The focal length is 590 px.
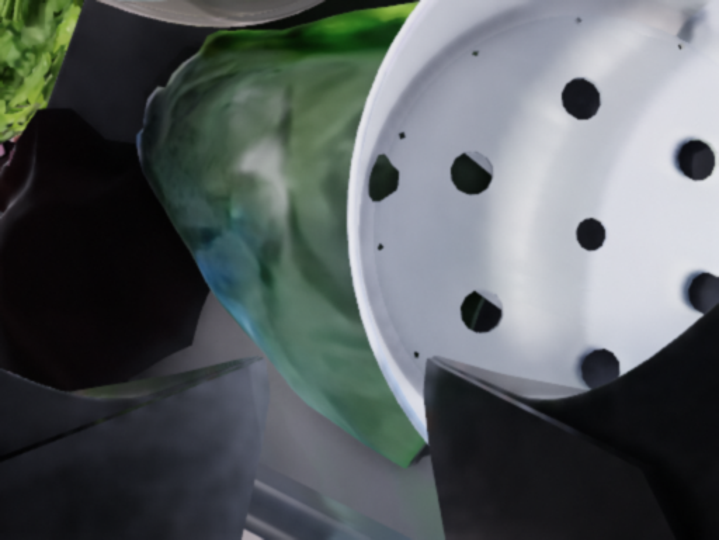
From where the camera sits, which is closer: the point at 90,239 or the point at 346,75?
the point at 346,75

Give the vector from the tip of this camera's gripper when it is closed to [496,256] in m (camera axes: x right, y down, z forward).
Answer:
(0.054, -0.027, 0.095)

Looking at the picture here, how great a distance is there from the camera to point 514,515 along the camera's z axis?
0.062m

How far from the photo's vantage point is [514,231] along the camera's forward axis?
22.2 centimetres

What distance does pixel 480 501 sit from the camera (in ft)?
0.253

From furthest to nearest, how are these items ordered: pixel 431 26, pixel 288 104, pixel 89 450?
pixel 288 104 > pixel 431 26 > pixel 89 450

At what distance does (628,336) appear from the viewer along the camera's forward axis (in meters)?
0.225

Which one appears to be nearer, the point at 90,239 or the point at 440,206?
the point at 440,206

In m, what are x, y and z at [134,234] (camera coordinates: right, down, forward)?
(-0.108, -0.017, 0.284)

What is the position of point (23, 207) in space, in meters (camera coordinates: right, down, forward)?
(-0.164, -0.030, 0.289)

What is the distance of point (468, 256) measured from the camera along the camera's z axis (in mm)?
220

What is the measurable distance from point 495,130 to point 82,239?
19.5cm

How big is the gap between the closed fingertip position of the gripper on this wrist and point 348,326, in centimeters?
9.5

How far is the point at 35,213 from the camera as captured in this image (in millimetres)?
281

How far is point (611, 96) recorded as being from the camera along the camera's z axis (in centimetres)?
22.6

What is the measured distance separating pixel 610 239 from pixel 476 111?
70 mm

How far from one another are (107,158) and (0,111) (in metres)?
0.220

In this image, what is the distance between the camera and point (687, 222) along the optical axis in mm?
228

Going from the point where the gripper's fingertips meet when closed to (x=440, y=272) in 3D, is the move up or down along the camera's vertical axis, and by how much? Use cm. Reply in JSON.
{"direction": "up", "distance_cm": 2.1}

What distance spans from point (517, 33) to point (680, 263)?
0.107m

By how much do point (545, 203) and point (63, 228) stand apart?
8.57 inches

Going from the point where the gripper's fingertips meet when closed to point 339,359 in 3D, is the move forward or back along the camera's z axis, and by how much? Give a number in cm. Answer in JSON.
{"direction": "forward", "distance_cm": 9.9}

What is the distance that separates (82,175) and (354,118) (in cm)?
16.3

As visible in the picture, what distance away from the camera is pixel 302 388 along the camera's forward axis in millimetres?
247

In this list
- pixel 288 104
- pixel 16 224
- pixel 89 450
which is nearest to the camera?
pixel 89 450

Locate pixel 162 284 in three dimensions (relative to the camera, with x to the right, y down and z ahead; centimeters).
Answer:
(-9.5, 0.7, 28.7)

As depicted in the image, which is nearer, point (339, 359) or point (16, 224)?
point (339, 359)
